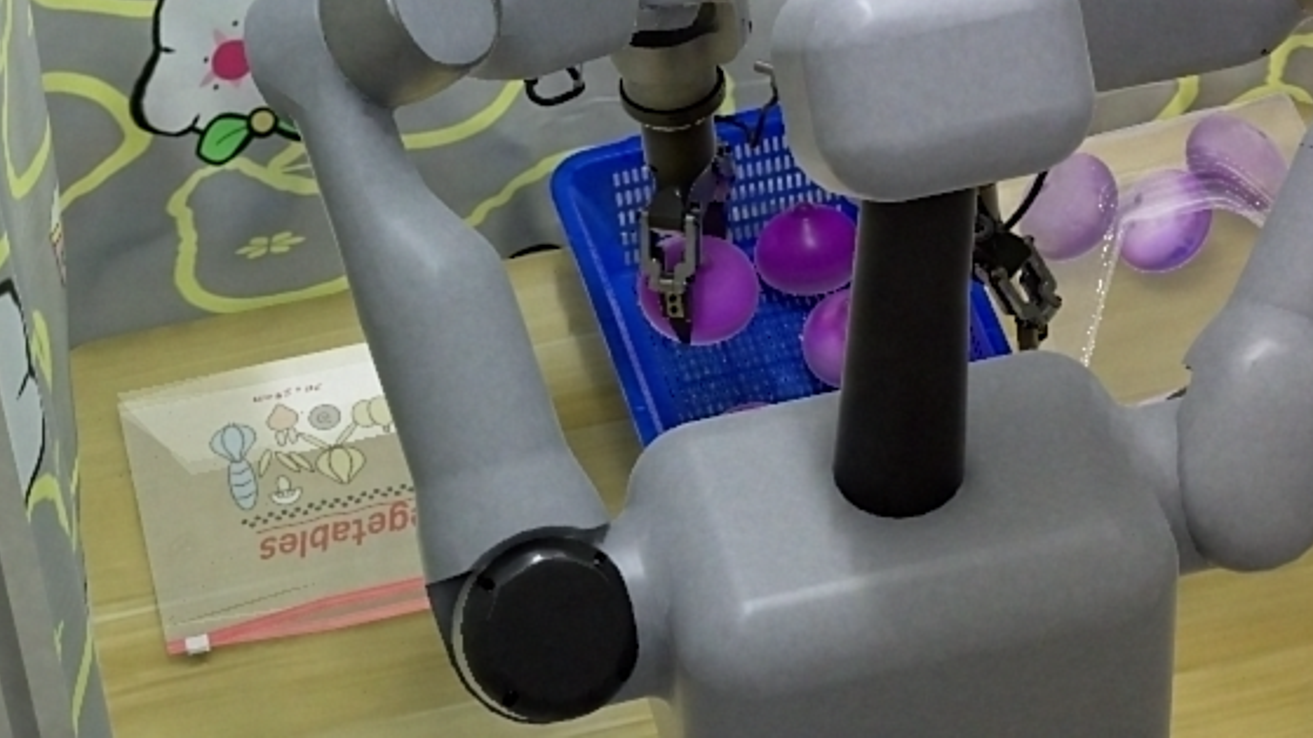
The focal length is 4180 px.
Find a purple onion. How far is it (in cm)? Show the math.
Location: (827, 250)
Endpoints: (805, 202), (805, 293)
Size in pixels = 293 - 202 = 91 px
Physical size ~ 6.6 cm
Distance from the camera = focal length * physical size / size in pixels = 4180 * 6.6 / 91 = 303.2 cm
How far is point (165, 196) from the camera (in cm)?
295.2
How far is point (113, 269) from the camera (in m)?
3.00
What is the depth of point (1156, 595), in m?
2.29
